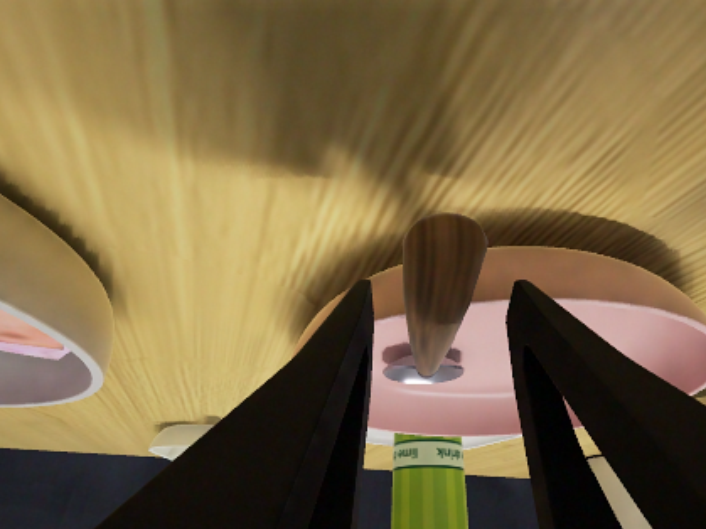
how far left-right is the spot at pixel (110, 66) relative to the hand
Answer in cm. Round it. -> left: 8 cm
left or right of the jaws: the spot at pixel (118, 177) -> left
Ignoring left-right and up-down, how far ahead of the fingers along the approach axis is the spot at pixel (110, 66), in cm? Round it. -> ~3 cm
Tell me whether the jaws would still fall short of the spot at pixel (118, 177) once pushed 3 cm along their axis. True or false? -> true
